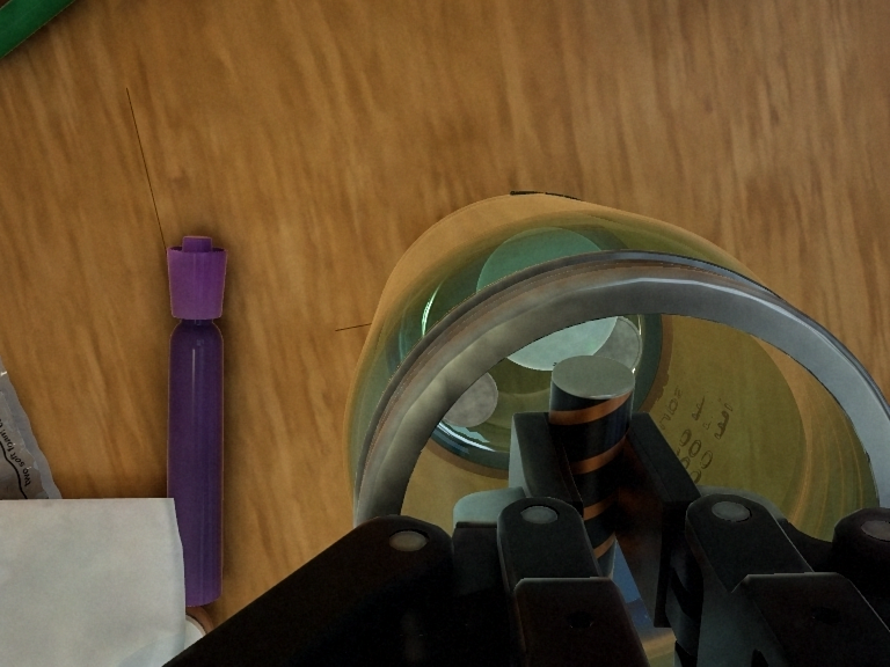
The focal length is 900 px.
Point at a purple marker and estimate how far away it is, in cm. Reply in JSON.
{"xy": [203, 467], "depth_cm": 28.9}
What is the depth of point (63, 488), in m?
0.307
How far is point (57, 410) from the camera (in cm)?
30.2
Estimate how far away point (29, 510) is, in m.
0.287
